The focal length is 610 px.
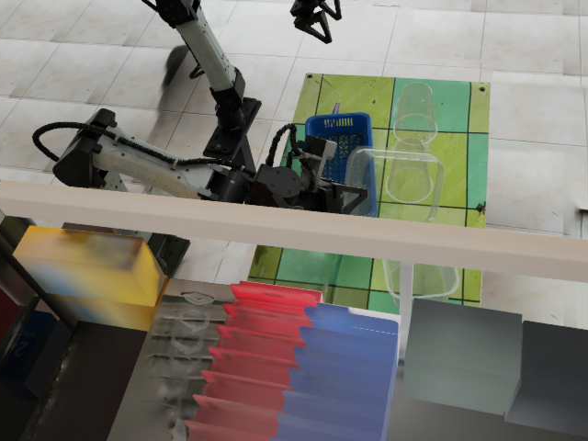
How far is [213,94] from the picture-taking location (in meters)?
1.45

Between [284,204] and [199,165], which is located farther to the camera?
[199,165]

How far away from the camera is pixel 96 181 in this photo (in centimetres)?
101.4

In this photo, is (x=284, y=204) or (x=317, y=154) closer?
(x=284, y=204)

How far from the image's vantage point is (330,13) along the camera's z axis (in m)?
1.30

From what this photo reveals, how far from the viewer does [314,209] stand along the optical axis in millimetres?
1007

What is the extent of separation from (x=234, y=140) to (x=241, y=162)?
0.13 metres

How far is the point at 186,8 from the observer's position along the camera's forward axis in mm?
1249

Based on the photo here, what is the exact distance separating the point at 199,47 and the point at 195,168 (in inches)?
19.18

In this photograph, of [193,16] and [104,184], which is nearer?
[104,184]

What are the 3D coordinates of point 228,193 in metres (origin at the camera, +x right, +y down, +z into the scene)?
(-0.104, -0.043, 0.966)

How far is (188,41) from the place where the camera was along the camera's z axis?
1343mm

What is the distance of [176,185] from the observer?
96.3 centimetres

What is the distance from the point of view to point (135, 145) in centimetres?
94.5

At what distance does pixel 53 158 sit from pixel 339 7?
658mm

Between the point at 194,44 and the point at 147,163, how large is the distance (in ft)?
1.62

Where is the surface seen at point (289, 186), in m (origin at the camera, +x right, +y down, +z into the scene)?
(-0.006, -0.052, 0.918)
